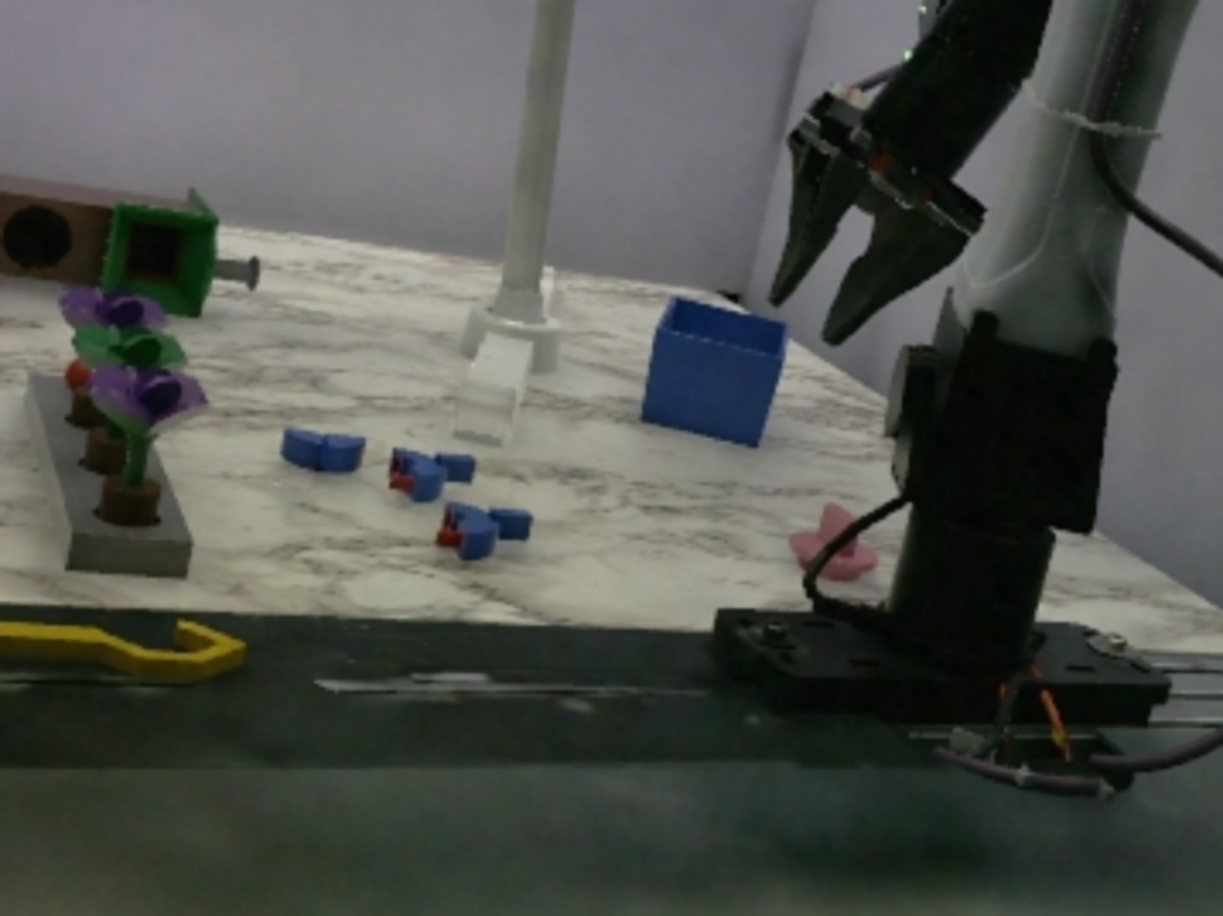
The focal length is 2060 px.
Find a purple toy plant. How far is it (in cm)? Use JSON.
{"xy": [128, 401], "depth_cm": 75.8}
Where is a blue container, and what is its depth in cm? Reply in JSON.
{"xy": [695, 367], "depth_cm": 117.7}
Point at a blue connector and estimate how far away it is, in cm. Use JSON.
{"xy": [483, 531], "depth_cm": 88.3}
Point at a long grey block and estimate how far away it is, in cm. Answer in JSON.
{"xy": [138, 548], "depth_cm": 77.4}
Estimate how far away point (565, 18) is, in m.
1.201
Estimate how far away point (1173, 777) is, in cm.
83.8
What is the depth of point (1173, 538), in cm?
123.0
